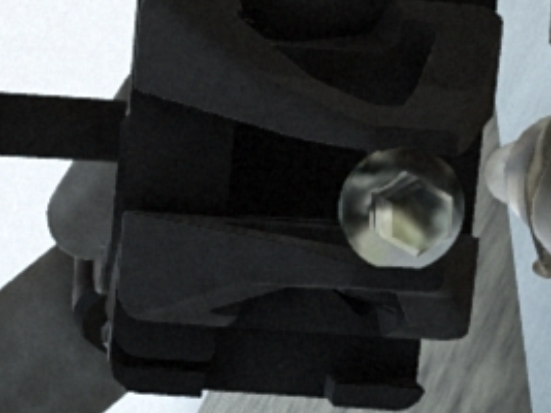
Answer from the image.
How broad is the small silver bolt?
18 millimetres
